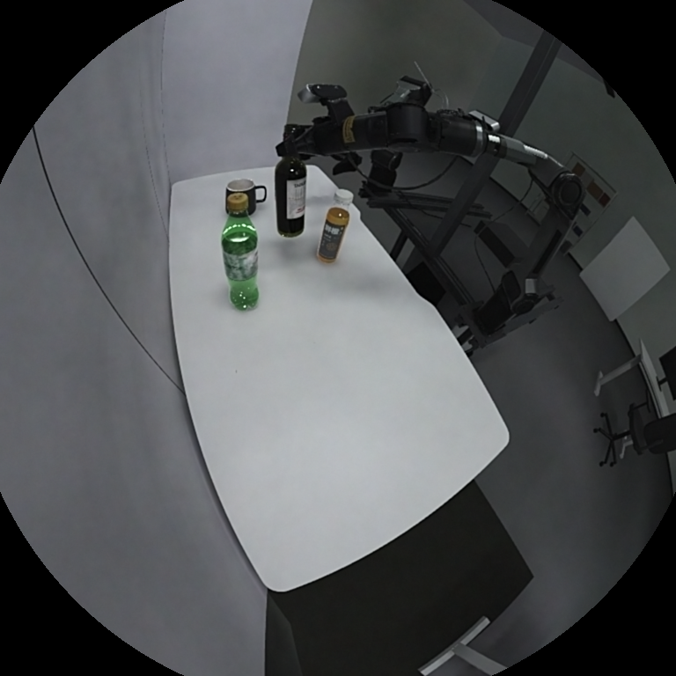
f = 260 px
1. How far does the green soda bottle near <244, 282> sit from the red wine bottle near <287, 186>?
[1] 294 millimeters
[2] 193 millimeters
2
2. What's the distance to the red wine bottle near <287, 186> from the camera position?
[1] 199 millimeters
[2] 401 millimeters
2
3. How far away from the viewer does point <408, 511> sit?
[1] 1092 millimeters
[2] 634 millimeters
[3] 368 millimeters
3
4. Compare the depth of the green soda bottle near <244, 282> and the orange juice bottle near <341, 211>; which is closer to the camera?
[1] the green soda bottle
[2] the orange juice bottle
1
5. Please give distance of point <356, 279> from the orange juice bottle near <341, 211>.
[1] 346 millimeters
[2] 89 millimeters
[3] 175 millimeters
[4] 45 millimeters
3
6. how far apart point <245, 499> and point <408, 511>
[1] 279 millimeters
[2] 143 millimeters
1
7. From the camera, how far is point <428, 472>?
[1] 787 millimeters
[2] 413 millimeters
2
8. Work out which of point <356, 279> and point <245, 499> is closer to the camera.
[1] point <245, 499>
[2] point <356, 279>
1
